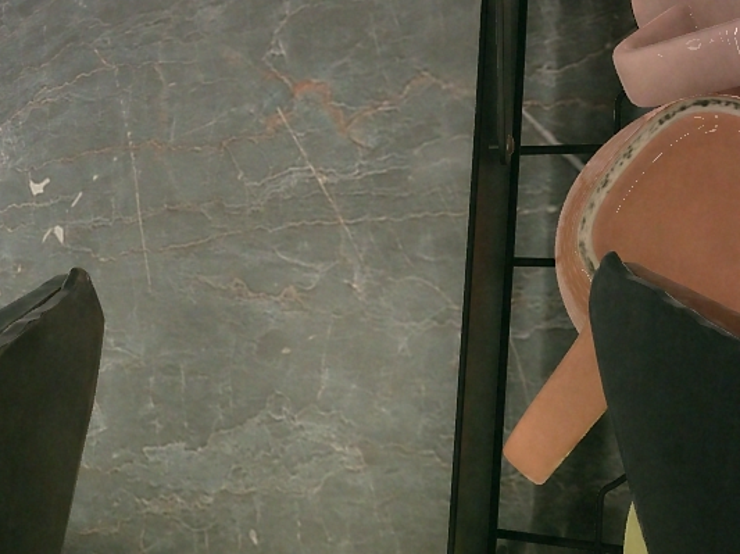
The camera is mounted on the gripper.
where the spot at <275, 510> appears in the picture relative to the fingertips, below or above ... Below
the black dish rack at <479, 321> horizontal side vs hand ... Right
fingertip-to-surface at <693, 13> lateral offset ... Right 97 mm
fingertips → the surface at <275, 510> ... 238 mm
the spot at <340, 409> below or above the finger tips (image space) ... Below
